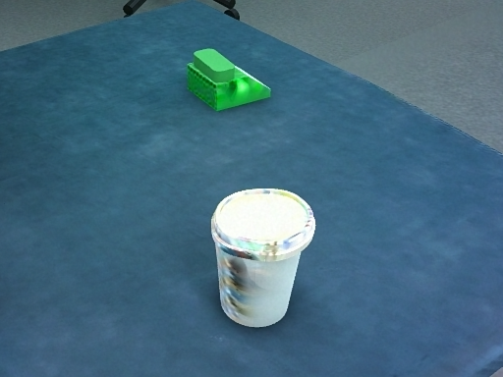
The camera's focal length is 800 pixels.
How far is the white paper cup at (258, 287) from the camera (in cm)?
64.4
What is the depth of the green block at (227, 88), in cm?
96.0
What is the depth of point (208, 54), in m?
0.94
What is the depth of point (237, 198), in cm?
62.9
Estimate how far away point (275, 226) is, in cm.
60.0
